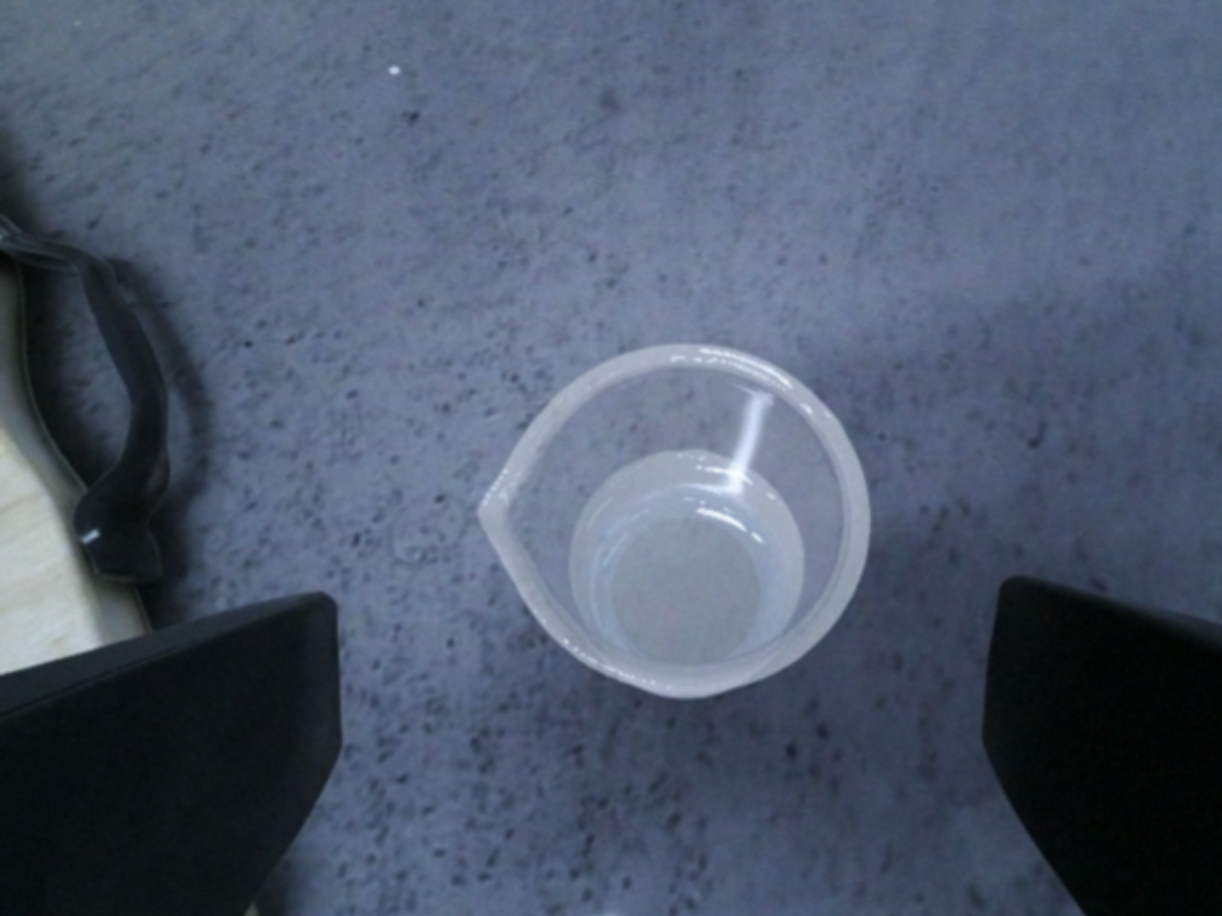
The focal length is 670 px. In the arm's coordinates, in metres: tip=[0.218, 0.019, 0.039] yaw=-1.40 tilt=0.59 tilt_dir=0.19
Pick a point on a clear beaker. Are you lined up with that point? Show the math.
Clear beaker: at (633, 553)
Spot straight below the gripper: (674, 680)
Offset right in the picture ≈ -0.007 m
Offset up in the picture ≈ 0.023 m
Picture right, in the arm's axes = (cos(yaw), sin(yaw)) = (cos(-1.40), sin(-1.40)) = (0.170, -0.985)
Picture up, in the arm's axes = (-sin(yaw), cos(yaw)) = (0.985, 0.170)
Move = offset right · picture right + offset up · picture up = -0.007 · (0.170, -0.985) + 0.023 · (0.985, 0.170) = (0.021, 0.011) m
Goal = tip + move = (0.218, 0.019) + (0.021, 0.011) = (0.239, 0.030) m
Distance to move = √(0.021² + 0.011²) = 0.024 m
Lined up (within 0.02 m)? 0.024 ≥ 0.02, so no
